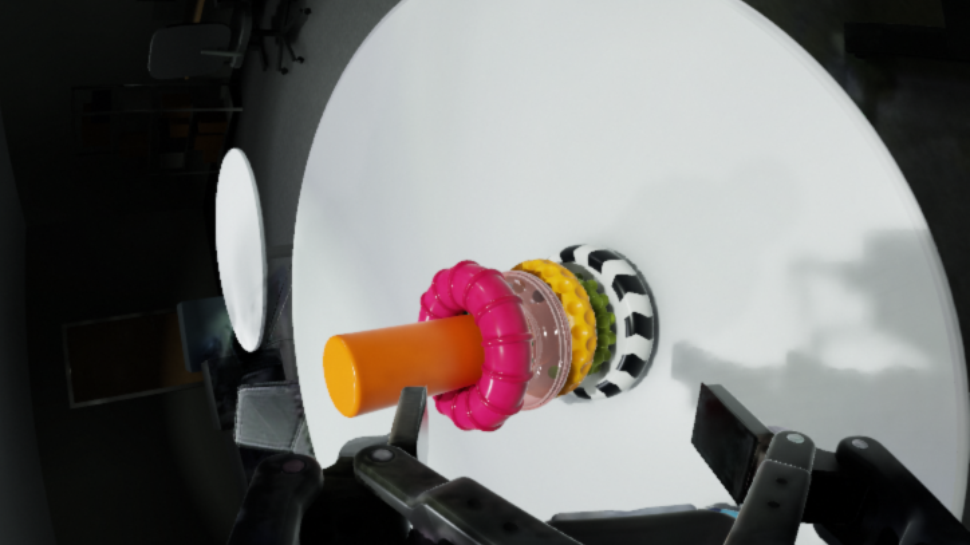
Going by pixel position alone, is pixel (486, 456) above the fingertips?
no
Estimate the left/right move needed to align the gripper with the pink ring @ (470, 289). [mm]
left by 27
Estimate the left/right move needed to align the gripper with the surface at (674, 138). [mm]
right by 96
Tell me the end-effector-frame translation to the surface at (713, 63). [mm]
right by 113; up by 139; forward by 132
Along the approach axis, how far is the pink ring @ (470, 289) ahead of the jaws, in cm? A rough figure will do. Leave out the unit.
11
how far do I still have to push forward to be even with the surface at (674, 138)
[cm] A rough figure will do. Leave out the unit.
15
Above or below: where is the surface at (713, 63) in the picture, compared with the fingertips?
above
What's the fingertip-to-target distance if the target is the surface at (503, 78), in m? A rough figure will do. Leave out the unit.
0.32
